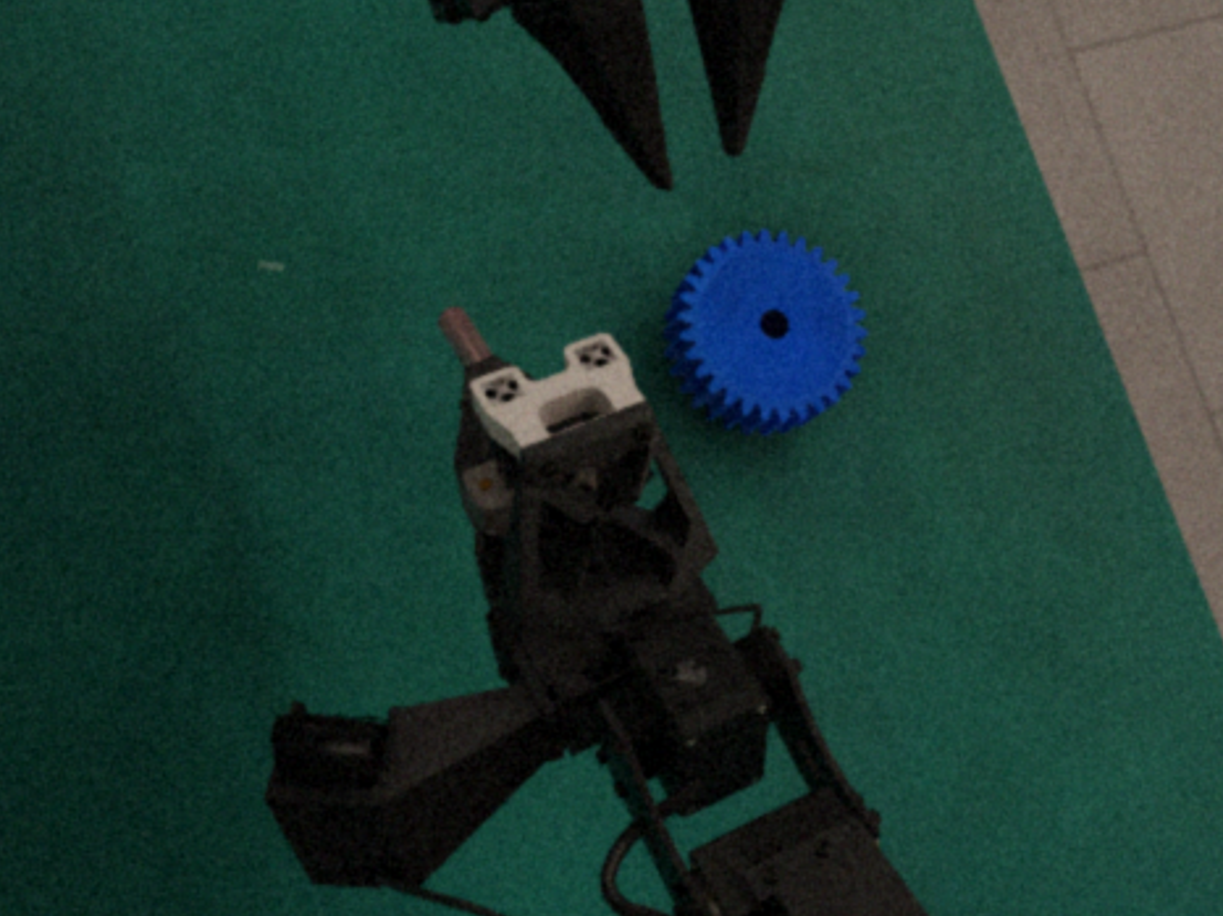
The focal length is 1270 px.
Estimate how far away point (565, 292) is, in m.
0.648
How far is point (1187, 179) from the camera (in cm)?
164.8
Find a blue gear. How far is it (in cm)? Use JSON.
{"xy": [757, 308], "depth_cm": 62.1}
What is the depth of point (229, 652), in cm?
58.3
